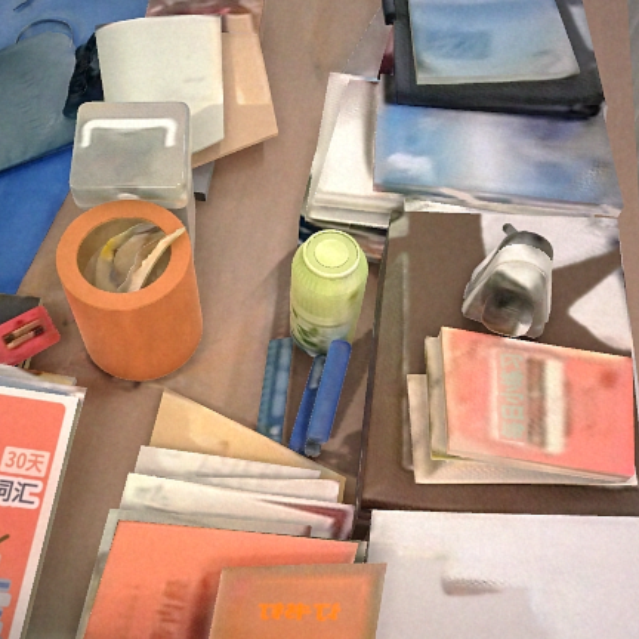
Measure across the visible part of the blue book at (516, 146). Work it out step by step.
True size: about 27.5 cm
Edges: (375, 132), (612, 157)
Size in pixels = sqrt((612 - 375)^2 + (157 - 132)^2) = 238 px
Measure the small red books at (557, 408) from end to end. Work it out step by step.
True size: about 17.1 cm
Edges: (442, 391), (632, 419)
Size in pixels = sqrt((632 - 442)^2 + (419 - 391)^2) = 192 px
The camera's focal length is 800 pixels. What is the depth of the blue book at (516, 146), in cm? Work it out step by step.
Depth = focal length * true size / size in pixels = 800 * 27.5 / 238 = 92.4 cm
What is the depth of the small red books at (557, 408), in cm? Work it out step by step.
Depth = focal length * true size / size in pixels = 800 * 17.1 / 192 = 71.3 cm
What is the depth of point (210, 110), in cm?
102.3
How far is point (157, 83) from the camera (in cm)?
105.2
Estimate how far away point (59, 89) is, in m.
1.12
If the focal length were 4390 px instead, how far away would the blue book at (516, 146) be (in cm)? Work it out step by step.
Depth = focal length * true size / size in pixels = 4390 * 27.5 / 238 = 507.2 cm
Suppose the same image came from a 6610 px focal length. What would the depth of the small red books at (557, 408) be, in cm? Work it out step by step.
Depth = focal length * true size / size in pixels = 6610 * 17.1 / 192 = 588.7 cm
